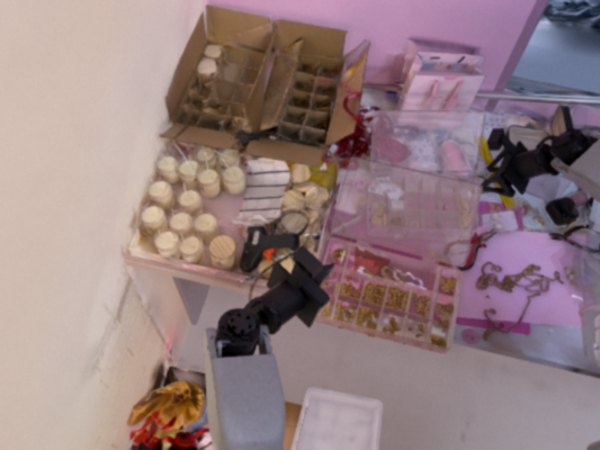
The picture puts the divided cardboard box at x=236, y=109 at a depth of 4.3 ft.
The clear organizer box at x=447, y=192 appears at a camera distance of 3.9 ft.
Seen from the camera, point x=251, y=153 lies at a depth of 3.9 ft.
